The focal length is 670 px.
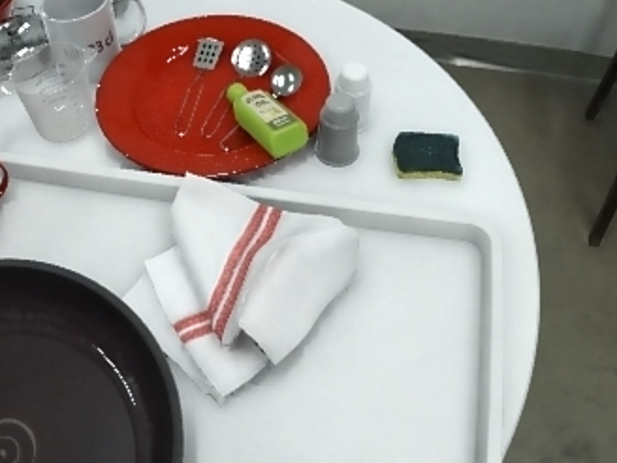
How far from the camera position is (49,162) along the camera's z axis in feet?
2.069

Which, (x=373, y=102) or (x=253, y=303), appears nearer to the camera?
(x=253, y=303)

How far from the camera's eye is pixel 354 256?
56.8 cm

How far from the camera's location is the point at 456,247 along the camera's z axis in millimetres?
614

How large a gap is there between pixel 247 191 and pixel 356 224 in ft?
0.346

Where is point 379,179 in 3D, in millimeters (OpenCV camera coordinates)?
(70, -51, 667)

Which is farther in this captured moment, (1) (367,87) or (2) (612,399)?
(2) (612,399)

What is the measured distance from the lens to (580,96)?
1809mm

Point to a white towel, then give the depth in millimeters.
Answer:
(189, 298), 559 millimeters

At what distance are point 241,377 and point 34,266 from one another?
192mm

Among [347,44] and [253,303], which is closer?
[253,303]

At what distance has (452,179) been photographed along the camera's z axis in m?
0.665

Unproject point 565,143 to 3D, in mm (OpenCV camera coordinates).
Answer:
(688, -224, 1699)

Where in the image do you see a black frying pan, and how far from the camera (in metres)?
(4, 437), 0.489 metres

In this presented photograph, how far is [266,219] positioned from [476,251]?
197mm

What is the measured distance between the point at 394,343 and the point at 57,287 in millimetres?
284

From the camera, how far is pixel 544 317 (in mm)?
1401

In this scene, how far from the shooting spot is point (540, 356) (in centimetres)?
134.6

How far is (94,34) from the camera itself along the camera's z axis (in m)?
0.690
